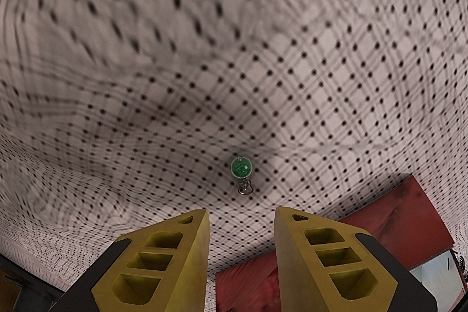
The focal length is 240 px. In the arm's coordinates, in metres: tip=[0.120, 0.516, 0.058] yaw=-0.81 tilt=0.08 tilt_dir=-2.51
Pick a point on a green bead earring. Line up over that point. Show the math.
Green bead earring: pixel (244, 165)
Spot straight below the gripper: (241, 177)
Offset right in the picture ≈ 0.002 m
Offset up in the picture ≈ 0.011 m
Picture right, in the arm's axes = (cos(yaw), sin(yaw)) = (cos(-0.81), sin(-0.81)) = (0.689, -0.724)
Picture up, in the arm's axes = (-sin(yaw), cos(yaw)) = (0.724, 0.689)
Move = offset right × picture right + offset up × picture up = 0.002 × (0.689, -0.724) + 0.011 × (0.724, 0.689) = (0.009, 0.006) m
Target = tip + move = (0.120, 0.516) + (0.009, 0.006) = (0.129, 0.522) m
Length of the move = √(0.009² + 0.006²) = 0.011 m
Lined up before the move (within 0.02 m)? 0.011 < 0.02, so yes
